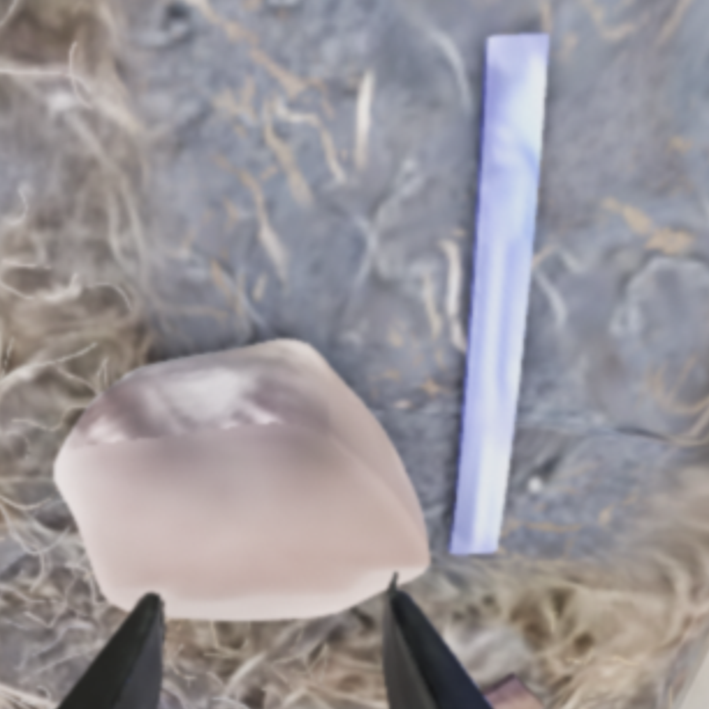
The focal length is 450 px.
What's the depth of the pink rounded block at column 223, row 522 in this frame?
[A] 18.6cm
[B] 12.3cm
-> A
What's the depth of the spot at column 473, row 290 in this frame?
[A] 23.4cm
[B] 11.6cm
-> A
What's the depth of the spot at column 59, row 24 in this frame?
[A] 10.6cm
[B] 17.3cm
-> B
